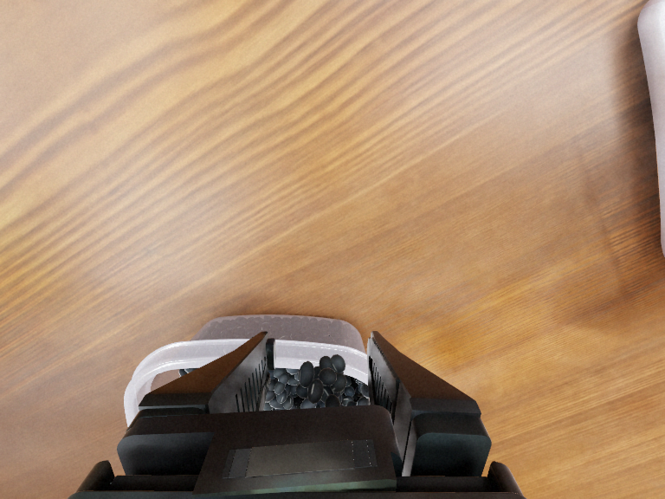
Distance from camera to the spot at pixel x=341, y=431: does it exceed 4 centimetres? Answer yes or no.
Yes
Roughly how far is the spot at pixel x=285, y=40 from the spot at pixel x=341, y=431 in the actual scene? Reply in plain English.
The distance is about 20.2 centimetres.
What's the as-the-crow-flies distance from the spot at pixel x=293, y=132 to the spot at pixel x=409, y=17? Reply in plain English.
I'd say 9.4 centimetres.
